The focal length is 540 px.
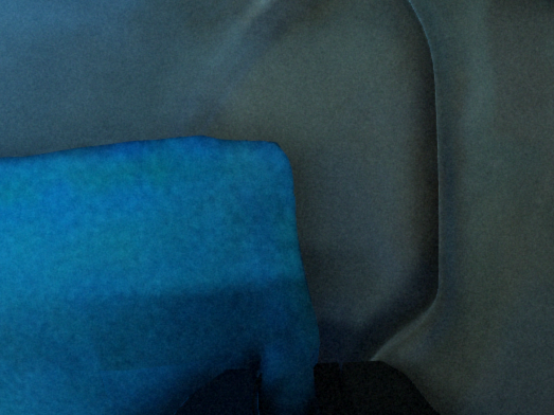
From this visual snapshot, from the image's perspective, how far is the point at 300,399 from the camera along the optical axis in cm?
7.9

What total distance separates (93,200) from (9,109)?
0.104ft

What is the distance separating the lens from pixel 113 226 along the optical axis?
0.085 m

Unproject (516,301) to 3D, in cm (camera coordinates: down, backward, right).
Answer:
(1.4, -7.4, 3.6)

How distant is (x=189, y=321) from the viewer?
85 millimetres

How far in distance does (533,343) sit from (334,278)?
0.048 m

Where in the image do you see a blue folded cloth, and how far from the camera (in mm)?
[75,391], 84 mm

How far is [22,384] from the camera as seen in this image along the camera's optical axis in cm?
8.3

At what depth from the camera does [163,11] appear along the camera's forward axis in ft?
0.324

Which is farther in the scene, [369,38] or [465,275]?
[369,38]

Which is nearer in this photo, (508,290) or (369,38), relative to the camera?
(508,290)

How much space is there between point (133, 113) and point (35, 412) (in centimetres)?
6.9

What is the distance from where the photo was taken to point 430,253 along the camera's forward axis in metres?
0.099

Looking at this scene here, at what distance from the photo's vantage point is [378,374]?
8.5 centimetres

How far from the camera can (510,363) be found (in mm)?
76

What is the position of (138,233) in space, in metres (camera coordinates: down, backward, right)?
(0.004, -0.085, -0.023)

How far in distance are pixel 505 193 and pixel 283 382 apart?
0.044 metres
